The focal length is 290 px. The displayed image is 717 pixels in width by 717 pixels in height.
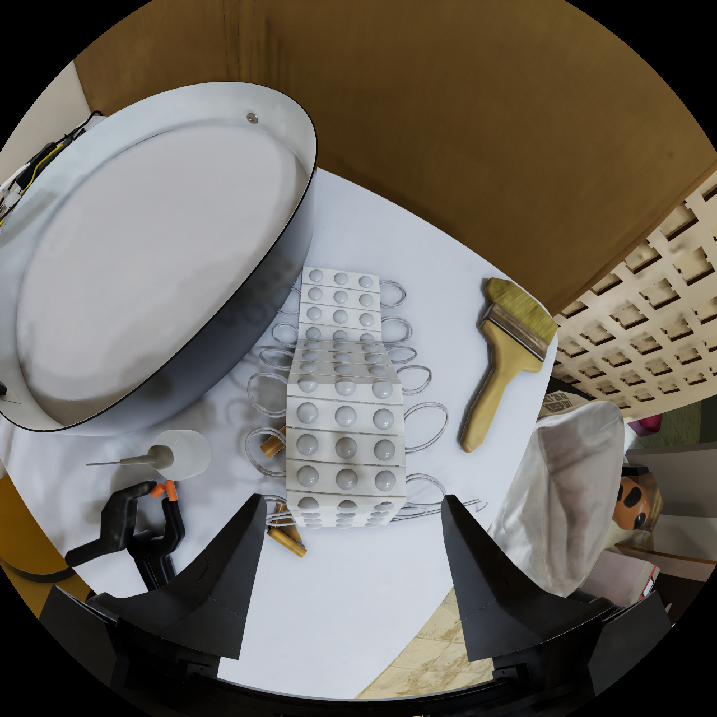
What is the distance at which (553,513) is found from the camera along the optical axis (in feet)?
1.858

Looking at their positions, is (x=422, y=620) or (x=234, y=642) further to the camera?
(x=422, y=620)

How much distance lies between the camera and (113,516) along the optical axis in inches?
6.09

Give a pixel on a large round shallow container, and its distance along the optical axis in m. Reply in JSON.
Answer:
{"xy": [206, 178], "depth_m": 0.288}

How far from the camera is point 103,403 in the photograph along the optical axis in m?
0.207

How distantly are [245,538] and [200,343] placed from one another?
0.129m

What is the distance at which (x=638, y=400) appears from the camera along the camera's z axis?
733 mm

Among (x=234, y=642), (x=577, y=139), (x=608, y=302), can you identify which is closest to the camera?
(x=234, y=642)

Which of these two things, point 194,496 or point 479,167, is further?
point 479,167

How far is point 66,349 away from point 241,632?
352 millimetres

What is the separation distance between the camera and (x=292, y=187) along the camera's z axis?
0.976ft

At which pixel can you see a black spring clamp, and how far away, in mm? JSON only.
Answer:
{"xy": [111, 541], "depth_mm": 144}

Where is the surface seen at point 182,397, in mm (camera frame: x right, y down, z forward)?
(-146, 33, 205)

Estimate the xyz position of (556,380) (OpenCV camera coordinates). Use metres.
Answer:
(0.517, 0.058, 0.619)

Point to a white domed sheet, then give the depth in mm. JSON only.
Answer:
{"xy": [332, 424], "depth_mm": 179}

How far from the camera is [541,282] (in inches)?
16.32

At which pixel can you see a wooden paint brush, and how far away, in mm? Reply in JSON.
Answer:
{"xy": [520, 319], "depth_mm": 283}

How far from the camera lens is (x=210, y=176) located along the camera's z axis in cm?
28.9

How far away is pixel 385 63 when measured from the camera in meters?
0.214

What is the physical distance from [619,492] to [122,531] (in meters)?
1.704

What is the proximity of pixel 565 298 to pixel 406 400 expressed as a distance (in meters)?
0.391

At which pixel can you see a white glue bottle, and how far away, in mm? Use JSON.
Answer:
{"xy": [180, 443], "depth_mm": 178}
